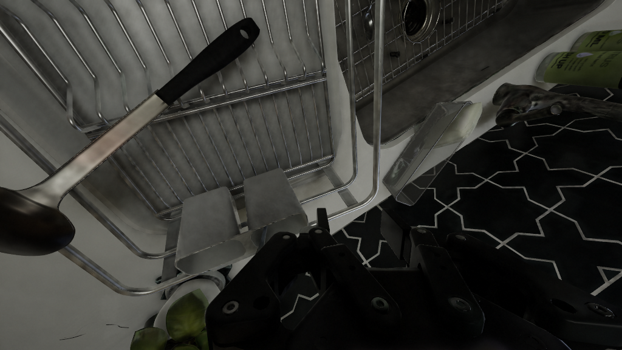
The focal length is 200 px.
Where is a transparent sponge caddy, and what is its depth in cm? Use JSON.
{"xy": [426, 162], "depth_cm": 45.3}
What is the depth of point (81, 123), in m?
0.218
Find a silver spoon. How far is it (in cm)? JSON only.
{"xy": [365, 23], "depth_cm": 50.1}
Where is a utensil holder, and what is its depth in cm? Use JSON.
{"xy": [214, 235], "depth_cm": 22.8}
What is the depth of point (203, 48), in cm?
24.1
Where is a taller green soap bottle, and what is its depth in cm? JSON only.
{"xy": [608, 70], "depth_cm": 38.8}
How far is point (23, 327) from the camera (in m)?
0.339
